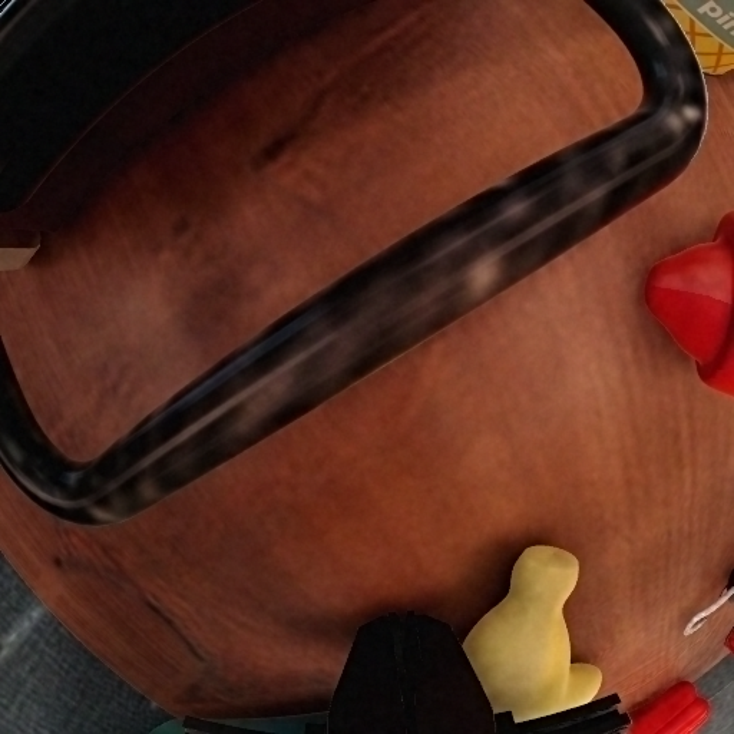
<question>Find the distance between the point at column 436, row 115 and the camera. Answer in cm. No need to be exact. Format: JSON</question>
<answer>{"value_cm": 6}</answer>
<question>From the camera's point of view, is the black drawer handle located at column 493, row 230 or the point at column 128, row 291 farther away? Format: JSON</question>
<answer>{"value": "point at column 128, row 291"}</answer>
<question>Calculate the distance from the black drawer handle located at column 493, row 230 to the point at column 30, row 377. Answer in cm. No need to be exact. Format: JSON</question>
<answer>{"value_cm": 11}</answer>
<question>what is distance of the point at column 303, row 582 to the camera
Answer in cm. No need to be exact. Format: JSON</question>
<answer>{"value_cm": 8}</answer>
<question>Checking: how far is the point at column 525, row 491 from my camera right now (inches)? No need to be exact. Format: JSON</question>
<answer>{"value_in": 3}</answer>
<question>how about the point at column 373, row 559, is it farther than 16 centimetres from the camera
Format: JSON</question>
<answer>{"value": false}</answer>
